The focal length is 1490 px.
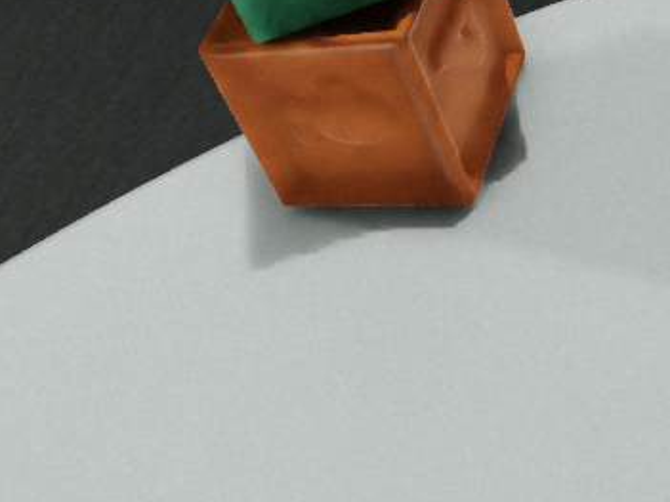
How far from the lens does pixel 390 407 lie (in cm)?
32.6

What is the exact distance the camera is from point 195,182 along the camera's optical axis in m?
0.403

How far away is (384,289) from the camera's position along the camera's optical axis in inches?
13.79

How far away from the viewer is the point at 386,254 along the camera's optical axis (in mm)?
358

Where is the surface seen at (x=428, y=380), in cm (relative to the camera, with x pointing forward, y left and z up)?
(32.7, -2.1, -2.8)

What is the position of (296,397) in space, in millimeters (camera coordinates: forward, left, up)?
(338, 8, -33)

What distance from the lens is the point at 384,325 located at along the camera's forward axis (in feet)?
1.123

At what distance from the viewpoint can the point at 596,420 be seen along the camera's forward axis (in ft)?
0.992

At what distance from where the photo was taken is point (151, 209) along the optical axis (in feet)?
1.321

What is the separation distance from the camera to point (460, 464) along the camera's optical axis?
308 mm

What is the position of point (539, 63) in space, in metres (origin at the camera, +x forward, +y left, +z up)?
(0.384, -0.053, 0.049)

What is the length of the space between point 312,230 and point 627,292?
0.087m

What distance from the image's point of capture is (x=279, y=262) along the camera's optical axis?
1.213 ft
